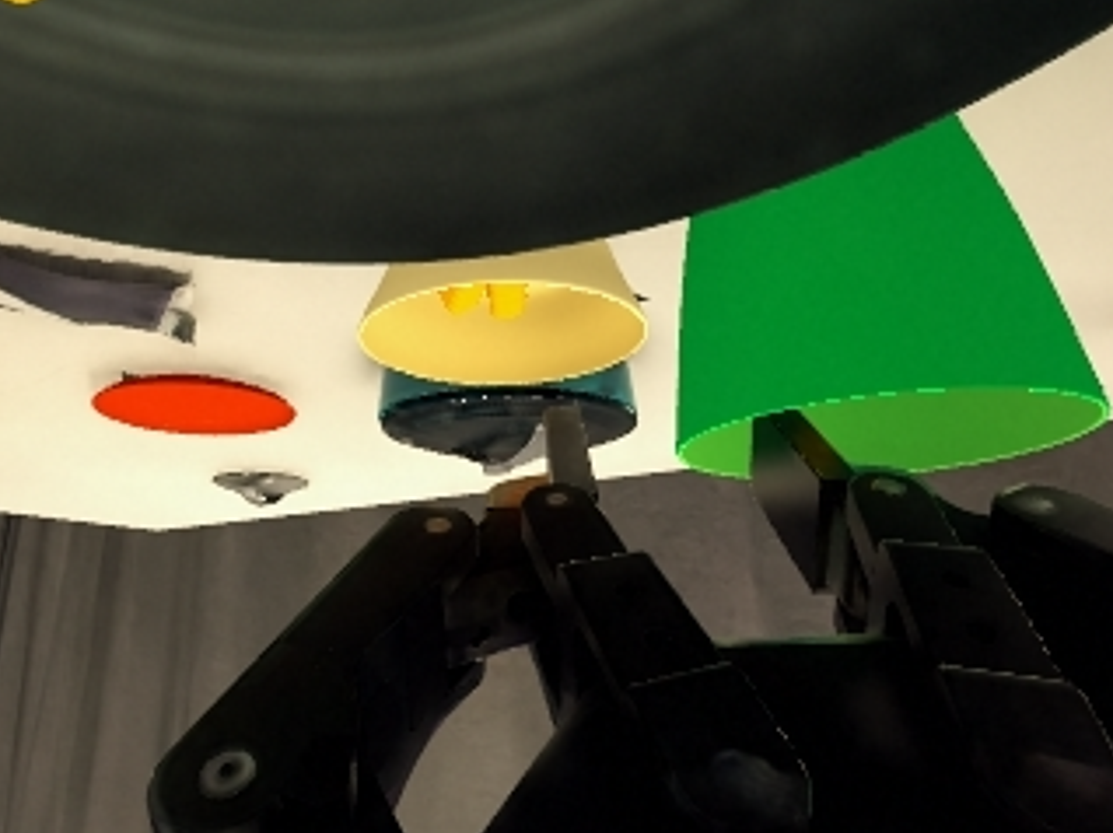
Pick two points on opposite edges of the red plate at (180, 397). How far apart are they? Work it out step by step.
Real size ≈ 9.5 cm
Opposite edges: (94, 397), (297, 412)
Size in the image = √((297 − 94)² + (412 − 397)²) = 204 px
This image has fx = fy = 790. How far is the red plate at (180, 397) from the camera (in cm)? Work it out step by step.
Depth = focal length × real size / size in the image = 790 × 9.5 / 204 = 36.8 cm
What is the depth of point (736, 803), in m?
0.064
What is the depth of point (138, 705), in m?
1.509
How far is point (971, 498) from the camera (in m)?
0.845
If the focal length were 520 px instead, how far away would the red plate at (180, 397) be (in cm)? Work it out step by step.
Depth = focal length × real size / size in the image = 520 × 9.5 / 204 = 24.2 cm
